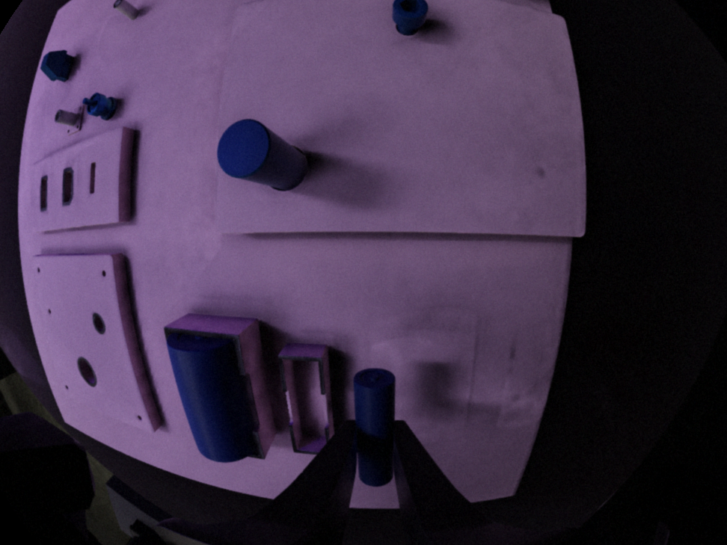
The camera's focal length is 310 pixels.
Q: Move the end effector until it points at the blue cylindrical connector at (105,104) — how far in each direction, sideways and vertical? Answer in a sentence.
A: You'd go 14.5 cm left and 14.6 cm up.
Q: In the wrist image, what vertical offset does the blue fastener at (410,9) have from the end effector's pointing axis? Answer in a sentence.
A: It's 15.7 cm up.
Q: how far ahead along the gripper direction is the blue cylindrical connector at (105,104)
Tell me briefly.
A: Approx. 2.8 cm.
Q: Give the lateral move that would center the gripper on the blue fastener at (410,9). Tell me briefly.
A: Something like 1.4 cm right.
Q: Along the approach vector, what's the offset from the TCP to the blue fastener at (410,9)? Tell me briefly.
A: Estimated 1.5 cm.
